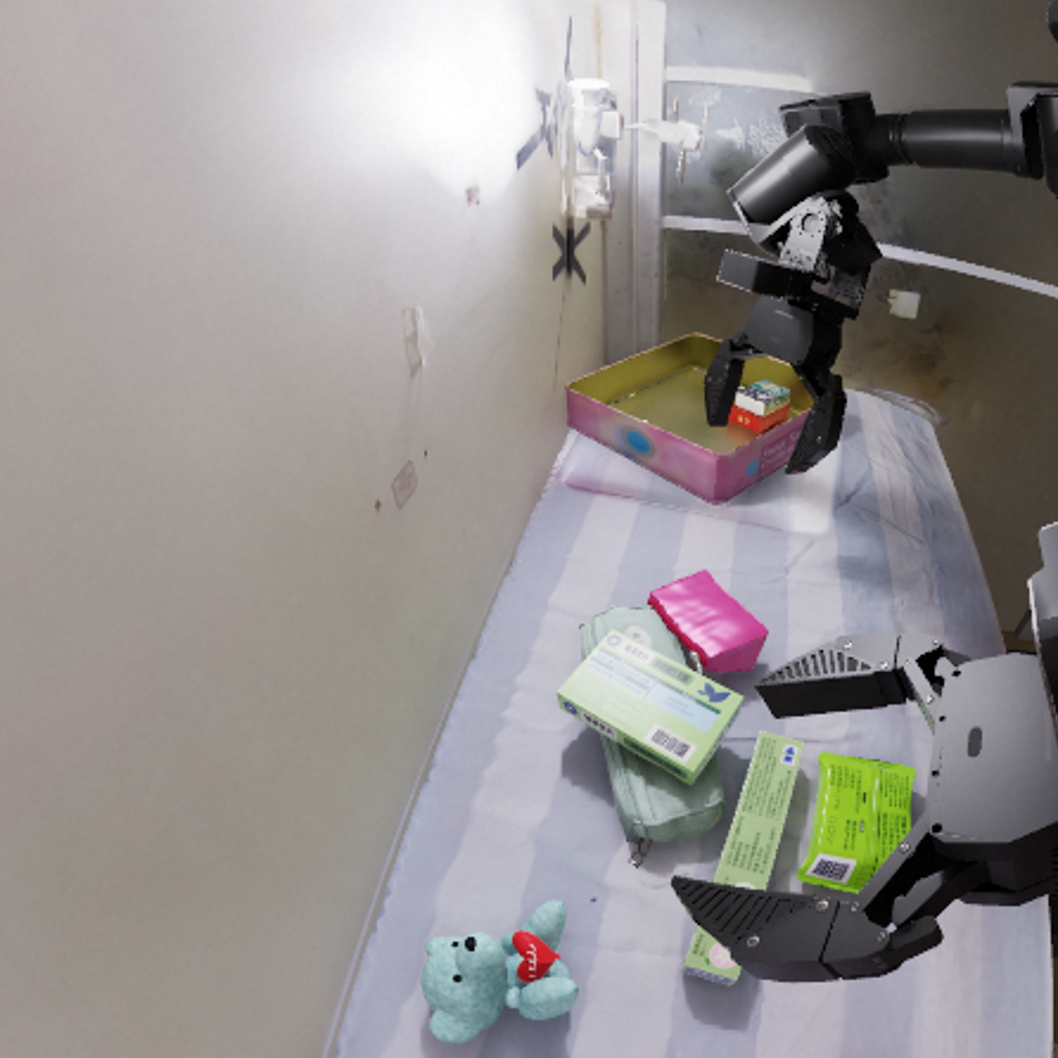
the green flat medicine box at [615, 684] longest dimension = 125 millimetres
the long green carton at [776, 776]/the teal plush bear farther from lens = The long green carton
